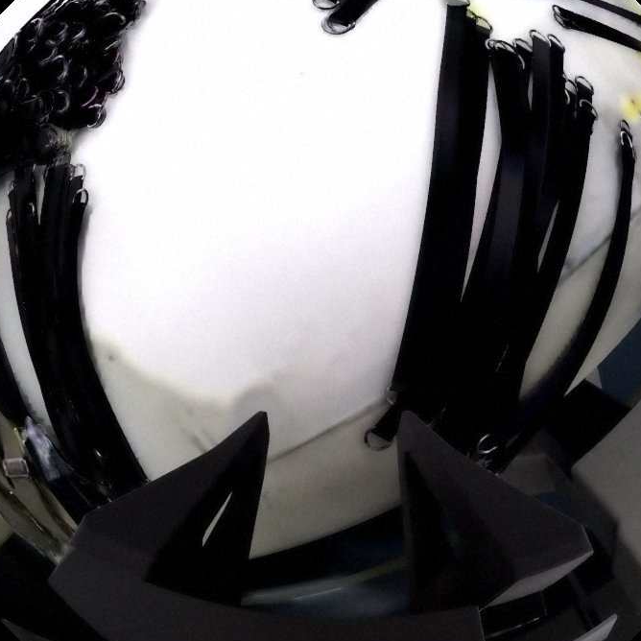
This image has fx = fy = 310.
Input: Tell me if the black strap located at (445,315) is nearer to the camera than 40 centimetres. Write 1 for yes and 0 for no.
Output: 1
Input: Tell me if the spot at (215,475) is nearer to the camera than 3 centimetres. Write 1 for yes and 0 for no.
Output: 0
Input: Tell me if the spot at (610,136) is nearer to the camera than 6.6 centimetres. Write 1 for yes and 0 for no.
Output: 0
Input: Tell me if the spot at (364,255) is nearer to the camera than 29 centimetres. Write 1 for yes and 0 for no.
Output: 1
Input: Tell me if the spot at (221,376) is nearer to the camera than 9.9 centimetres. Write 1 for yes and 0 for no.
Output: 0
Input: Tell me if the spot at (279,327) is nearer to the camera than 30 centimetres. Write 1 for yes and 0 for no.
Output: 1
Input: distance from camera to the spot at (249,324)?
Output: 21.9 centimetres
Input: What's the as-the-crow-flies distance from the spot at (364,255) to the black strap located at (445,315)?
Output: 7.1 centimetres
